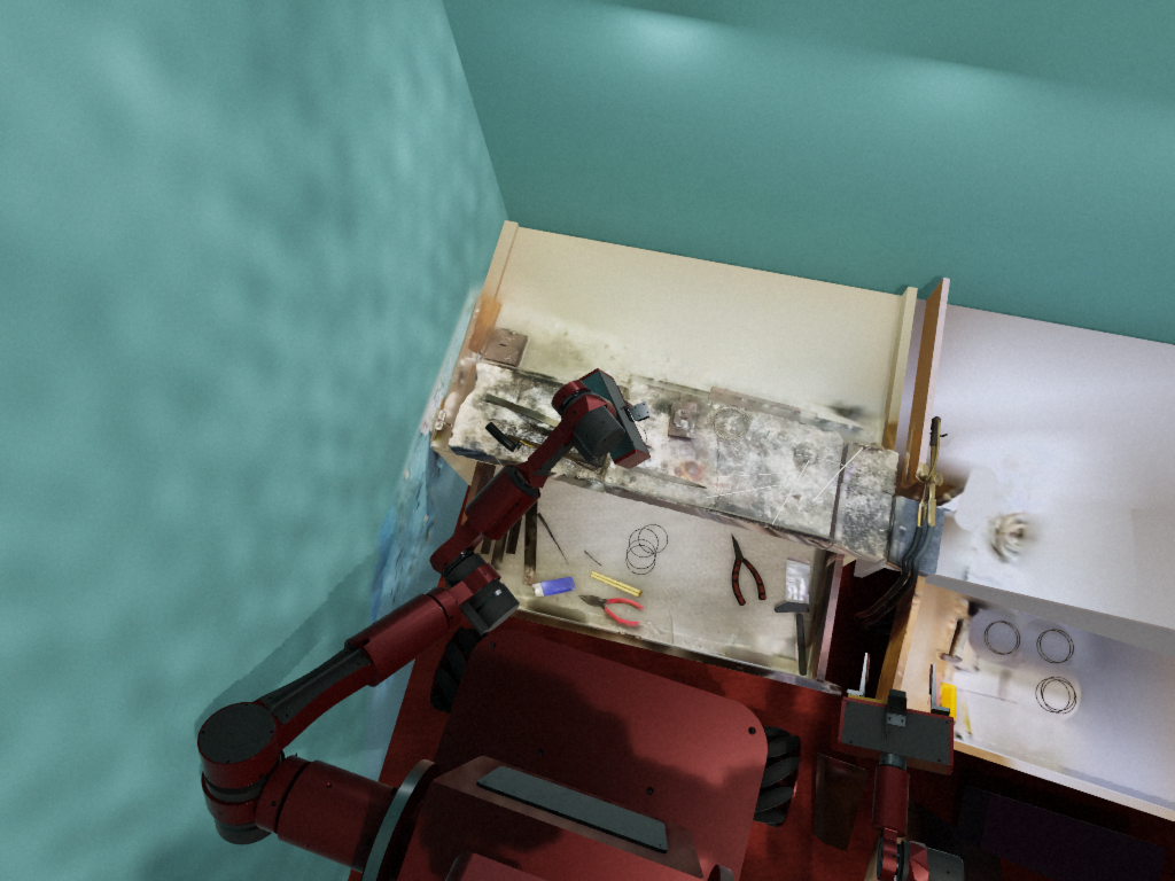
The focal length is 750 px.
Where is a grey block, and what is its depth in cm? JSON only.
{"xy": [876, 491], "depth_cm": 134.4}
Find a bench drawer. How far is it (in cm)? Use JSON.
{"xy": [694, 606], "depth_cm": 149.6}
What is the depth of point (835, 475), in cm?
133.5
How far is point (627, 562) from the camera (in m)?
1.53
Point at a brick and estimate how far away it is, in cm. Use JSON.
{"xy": [729, 399], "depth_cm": 140.4}
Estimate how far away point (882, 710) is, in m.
1.16
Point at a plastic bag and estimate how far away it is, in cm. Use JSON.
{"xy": [794, 591], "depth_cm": 148.1}
